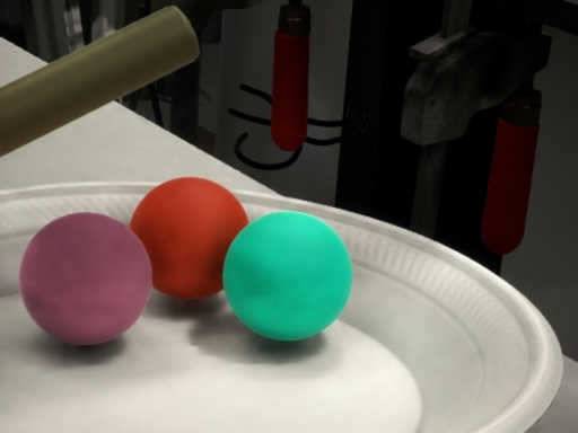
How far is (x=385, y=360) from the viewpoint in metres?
0.507

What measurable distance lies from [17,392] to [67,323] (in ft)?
0.089

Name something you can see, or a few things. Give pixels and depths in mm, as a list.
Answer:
- mauve ball (86, 295): 479 mm
- green ball (285, 250): 493 mm

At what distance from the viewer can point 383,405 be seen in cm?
47.7

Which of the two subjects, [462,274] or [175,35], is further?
[462,274]

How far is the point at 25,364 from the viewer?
485mm

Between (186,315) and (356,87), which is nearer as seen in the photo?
(186,315)

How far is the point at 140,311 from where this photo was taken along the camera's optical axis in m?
0.494

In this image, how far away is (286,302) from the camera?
0.493 meters

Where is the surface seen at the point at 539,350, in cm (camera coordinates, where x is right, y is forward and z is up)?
(7.0, 46.2, -3.7)

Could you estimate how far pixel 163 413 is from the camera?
1.517 feet

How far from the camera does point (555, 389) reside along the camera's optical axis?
44.3cm

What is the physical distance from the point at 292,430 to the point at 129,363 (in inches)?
2.41

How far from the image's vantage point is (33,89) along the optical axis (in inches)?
8.84

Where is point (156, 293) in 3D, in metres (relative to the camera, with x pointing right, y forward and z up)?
(-0.044, 0.543, -0.025)

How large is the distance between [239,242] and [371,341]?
54mm

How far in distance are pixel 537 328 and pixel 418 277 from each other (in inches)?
2.44

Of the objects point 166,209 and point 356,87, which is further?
point 356,87
